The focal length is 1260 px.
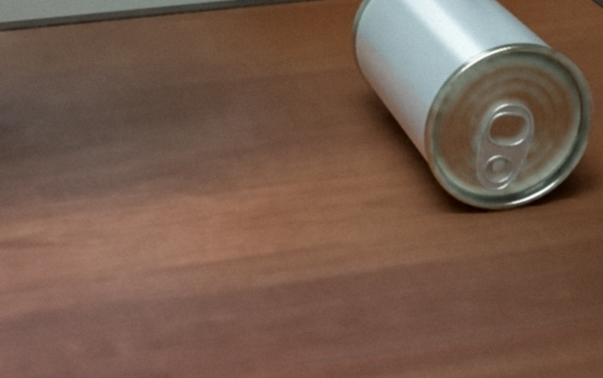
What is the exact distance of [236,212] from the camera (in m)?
0.395

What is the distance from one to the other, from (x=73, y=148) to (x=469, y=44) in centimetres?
14.8

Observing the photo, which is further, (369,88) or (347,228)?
(369,88)

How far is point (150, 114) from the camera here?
46.6 cm

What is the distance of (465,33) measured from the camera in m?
0.384

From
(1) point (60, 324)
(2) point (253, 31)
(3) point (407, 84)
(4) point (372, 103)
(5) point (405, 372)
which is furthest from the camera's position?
(2) point (253, 31)

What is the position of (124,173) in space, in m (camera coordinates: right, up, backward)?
(-0.059, 0.005, -0.422)

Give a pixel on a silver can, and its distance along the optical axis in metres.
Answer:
[463, 42], 0.380 metres

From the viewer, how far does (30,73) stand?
506mm

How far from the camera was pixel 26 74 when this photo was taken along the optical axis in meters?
0.505

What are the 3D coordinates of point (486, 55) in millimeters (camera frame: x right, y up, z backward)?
(54, 39, -366)

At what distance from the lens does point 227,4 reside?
1.880ft

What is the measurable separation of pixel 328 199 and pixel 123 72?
0.140m

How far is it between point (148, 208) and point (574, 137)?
0.135 metres

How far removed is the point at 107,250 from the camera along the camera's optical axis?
376 millimetres

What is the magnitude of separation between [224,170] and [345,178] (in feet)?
0.135

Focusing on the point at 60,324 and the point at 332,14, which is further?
the point at 332,14

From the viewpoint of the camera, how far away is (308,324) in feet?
1.105
